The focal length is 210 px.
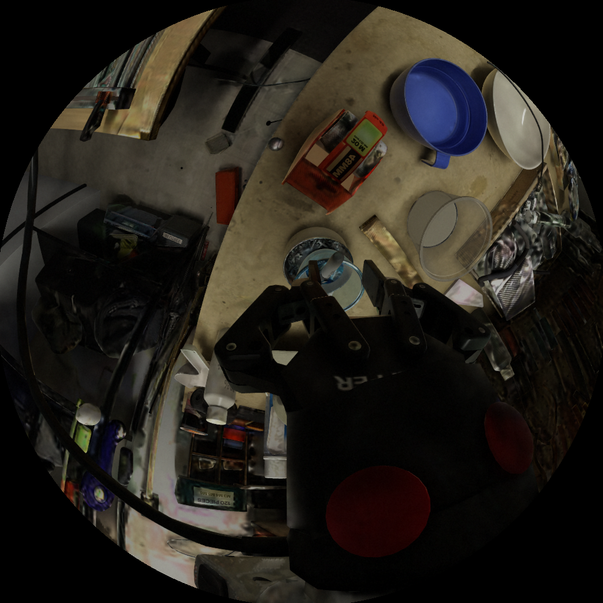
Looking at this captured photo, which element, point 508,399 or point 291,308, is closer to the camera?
point 291,308

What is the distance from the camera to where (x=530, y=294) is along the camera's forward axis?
10.08 inches

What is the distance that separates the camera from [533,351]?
25.8 centimetres

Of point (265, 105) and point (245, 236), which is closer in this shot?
point (245, 236)

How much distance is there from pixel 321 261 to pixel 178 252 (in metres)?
1.03

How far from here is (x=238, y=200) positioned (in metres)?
1.04

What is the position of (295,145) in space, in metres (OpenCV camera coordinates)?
(-0.006, -0.162, 0.177)

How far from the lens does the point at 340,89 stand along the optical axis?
0.13m

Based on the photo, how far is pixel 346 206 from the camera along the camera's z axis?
0.748 feet

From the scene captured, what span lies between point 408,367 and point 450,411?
0.138 ft

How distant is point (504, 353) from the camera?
0.901 ft

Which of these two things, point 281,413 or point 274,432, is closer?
point 281,413

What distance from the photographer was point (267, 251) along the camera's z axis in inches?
10.57

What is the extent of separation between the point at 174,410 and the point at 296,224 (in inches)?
44.35

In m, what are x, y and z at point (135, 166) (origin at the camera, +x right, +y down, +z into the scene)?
(-0.978, -0.791, 0.779)

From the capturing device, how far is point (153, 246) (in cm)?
96.2

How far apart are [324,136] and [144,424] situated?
4.089ft
